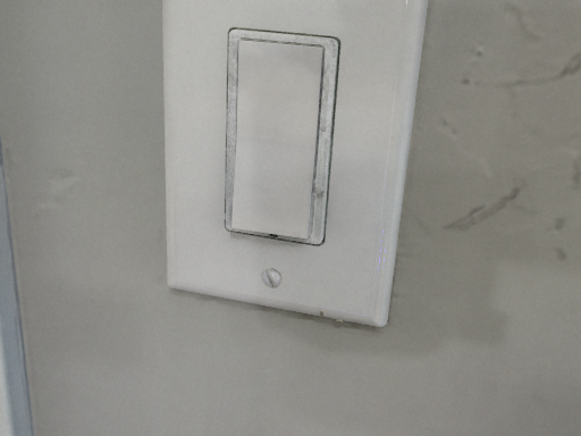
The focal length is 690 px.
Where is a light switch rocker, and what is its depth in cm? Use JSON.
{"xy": [262, 95], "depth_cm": 20.9}
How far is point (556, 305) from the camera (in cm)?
21.9
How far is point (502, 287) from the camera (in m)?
0.221
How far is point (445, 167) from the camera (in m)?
0.211
